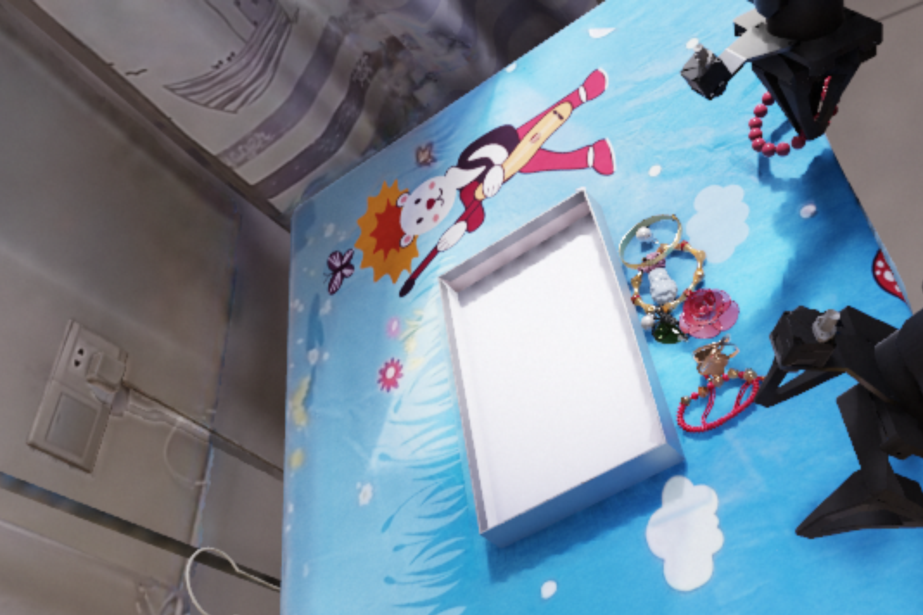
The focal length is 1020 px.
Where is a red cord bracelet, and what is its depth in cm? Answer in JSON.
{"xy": [737, 374], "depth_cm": 80.2}
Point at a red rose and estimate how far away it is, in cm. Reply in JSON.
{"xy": [718, 315], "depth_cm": 83.1}
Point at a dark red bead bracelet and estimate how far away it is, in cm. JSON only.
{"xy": [770, 147], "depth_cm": 86.1}
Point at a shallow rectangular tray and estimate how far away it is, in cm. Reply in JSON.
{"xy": [583, 367], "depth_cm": 90.5}
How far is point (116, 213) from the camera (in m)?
1.439
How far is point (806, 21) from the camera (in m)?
0.754
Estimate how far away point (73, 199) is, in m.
1.384
